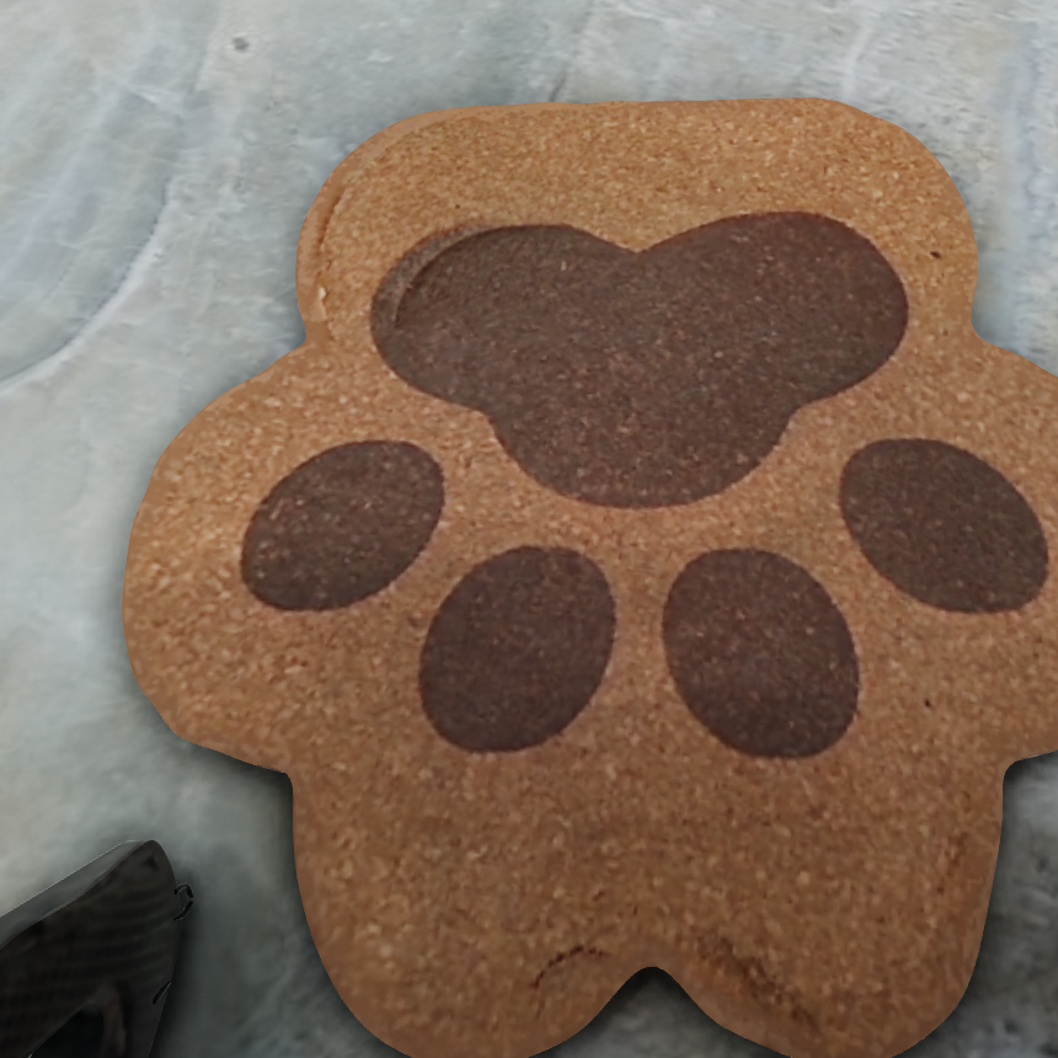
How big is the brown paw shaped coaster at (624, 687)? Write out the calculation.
Physical size ≈ 12.7 cm
Edge pixels: (358, 147), (934, 1029)
Size in the image = √((934 − 358)² + (1029 − 147)²) = 1053 px
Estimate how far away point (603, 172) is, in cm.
12.9
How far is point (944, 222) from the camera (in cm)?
12.4
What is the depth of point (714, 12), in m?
0.151
